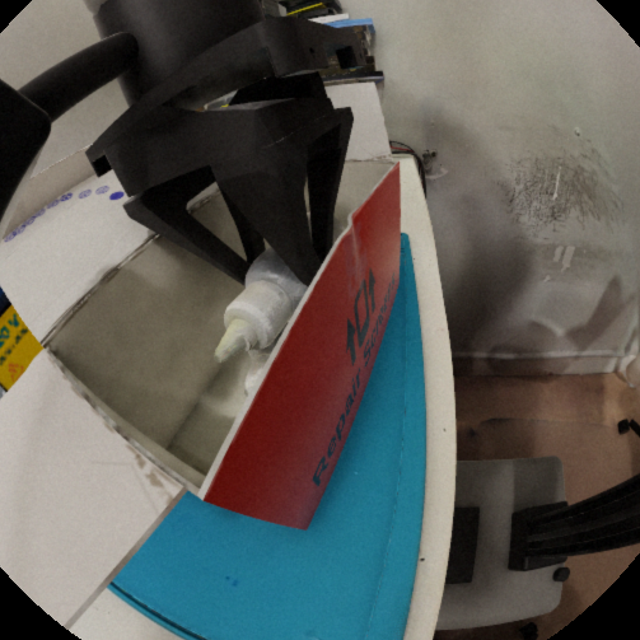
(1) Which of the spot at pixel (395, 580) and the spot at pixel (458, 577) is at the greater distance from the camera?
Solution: the spot at pixel (458, 577)
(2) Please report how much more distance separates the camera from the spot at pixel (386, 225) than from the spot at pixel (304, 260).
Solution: 37mm
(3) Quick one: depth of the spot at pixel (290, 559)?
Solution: 94mm
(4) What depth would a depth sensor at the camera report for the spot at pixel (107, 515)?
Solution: 30mm
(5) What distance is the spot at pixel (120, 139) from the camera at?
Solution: 61mm
